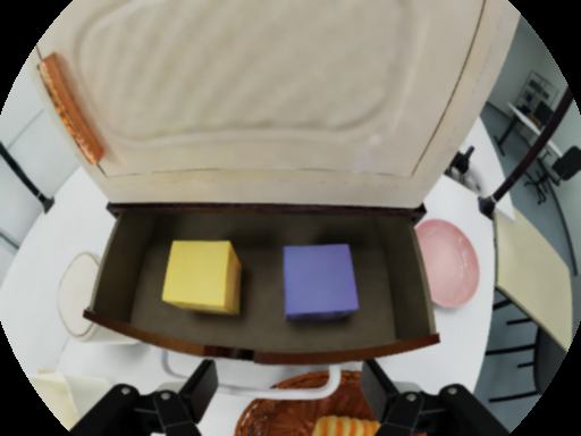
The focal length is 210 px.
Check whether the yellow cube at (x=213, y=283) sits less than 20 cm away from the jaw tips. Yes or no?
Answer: Yes
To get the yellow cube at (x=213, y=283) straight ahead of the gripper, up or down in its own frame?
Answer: Up
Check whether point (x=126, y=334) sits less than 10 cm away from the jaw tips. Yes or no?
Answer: No
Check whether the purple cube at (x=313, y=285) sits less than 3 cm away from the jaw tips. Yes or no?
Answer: No
